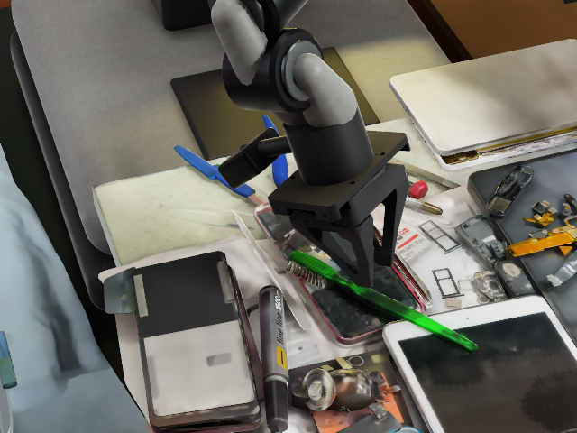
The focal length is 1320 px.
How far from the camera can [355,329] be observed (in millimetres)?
1035

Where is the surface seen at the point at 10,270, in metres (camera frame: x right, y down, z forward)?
(-0.325, 0.063, 1.540)

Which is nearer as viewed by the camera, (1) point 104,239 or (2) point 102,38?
(1) point 104,239

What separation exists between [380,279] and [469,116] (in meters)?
0.243

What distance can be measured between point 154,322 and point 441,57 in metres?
0.667

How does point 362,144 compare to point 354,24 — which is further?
point 354,24

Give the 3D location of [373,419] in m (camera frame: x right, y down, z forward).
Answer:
(0.061, 0.147, 0.952)

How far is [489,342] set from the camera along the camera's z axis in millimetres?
1013

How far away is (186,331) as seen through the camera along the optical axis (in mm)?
996

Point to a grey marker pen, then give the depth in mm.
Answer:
[274, 341], 998 mm

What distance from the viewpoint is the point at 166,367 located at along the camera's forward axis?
97.3 cm

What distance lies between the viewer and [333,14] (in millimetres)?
1597

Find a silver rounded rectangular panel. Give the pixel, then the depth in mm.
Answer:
(435, 104), 1259 mm

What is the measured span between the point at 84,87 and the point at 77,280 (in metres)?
0.226

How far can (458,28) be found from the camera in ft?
5.442

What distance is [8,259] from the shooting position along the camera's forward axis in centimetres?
155.3

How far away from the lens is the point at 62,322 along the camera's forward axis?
4.829 feet

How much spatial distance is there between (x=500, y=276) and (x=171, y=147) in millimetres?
474

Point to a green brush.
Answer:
(306,260)

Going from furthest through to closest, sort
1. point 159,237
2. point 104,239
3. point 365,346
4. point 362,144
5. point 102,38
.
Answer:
point 102,38 > point 104,239 > point 159,237 > point 365,346 > point 362,144
